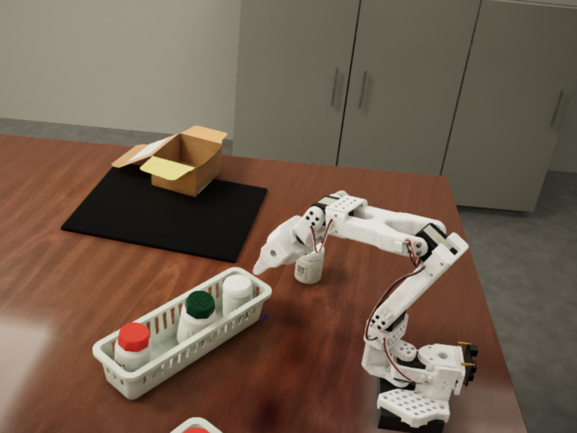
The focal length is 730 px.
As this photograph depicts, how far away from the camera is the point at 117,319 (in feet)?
3.360

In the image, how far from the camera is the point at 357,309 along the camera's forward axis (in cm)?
109.3

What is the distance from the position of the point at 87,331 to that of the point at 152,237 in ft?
0.763

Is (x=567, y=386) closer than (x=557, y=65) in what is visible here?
Yes

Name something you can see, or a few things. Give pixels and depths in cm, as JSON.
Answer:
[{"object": "cardboard box", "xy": [189, 153], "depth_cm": 139.6}, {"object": "black mat", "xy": [163, 225], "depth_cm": 122.0}, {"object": "white basket", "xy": [165, 343], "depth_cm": 98.8}]

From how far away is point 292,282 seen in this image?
113.4 cm

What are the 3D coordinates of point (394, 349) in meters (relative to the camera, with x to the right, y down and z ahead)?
(0.130, 0.163, 0.892)

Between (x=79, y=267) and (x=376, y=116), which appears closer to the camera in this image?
(x=79, y=267)

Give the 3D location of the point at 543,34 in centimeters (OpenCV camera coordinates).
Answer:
(87.0, -61.9, 248.8)

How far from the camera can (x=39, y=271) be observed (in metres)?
1.099

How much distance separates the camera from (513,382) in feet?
6.965

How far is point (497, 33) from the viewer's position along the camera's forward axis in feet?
8.165

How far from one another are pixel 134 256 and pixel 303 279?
269 millimetres

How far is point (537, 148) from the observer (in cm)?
272.0

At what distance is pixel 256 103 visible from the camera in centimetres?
264.6

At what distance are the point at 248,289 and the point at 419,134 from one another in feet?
5.974

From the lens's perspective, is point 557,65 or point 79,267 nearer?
point 79,267

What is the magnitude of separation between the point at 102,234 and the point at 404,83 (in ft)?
5.441
